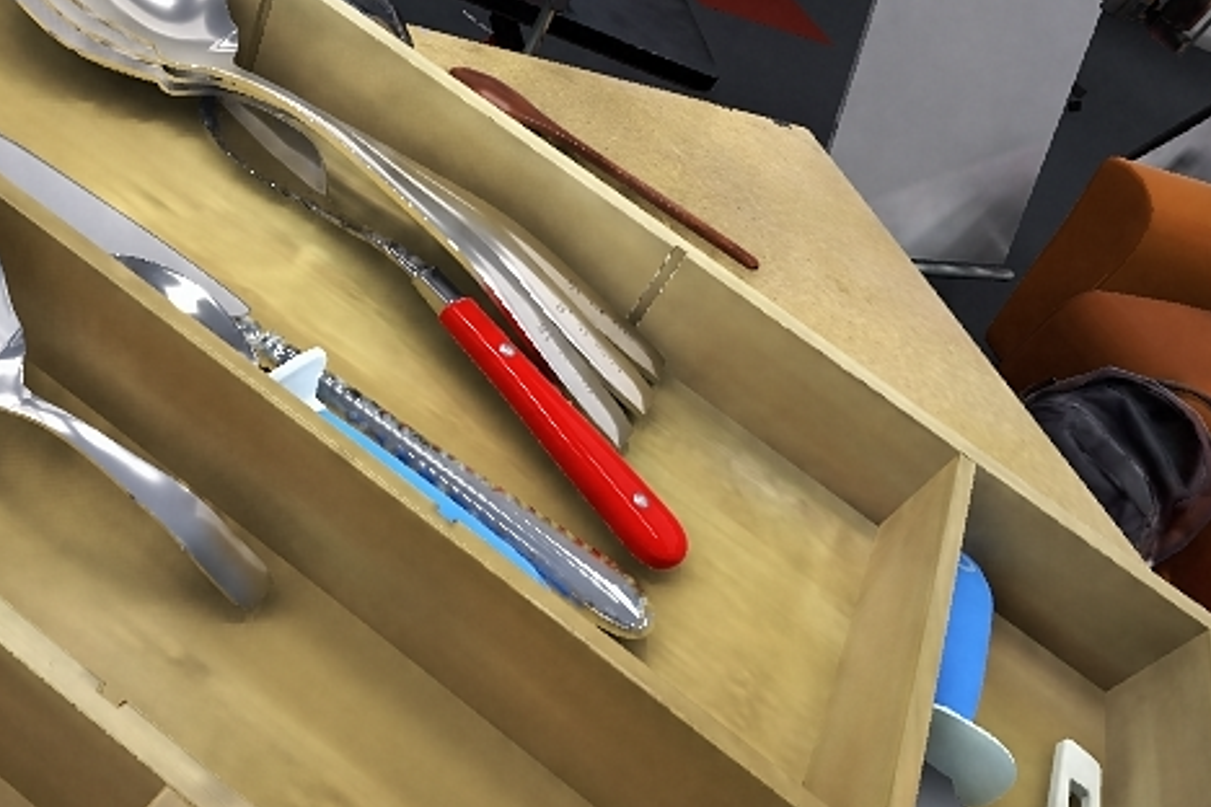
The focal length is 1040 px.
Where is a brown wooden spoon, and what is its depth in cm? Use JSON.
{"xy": [487, 86], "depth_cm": 65.4}
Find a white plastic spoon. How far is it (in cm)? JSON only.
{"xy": [1072, 777], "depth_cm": 26.2}
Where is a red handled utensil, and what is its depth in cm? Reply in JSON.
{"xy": [544, 409], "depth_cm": 26.2}
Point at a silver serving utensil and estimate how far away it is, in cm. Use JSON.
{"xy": [630, 381], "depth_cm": 29.6}
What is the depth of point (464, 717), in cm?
20.6
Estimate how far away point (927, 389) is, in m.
0.641
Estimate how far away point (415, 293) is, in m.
0.293
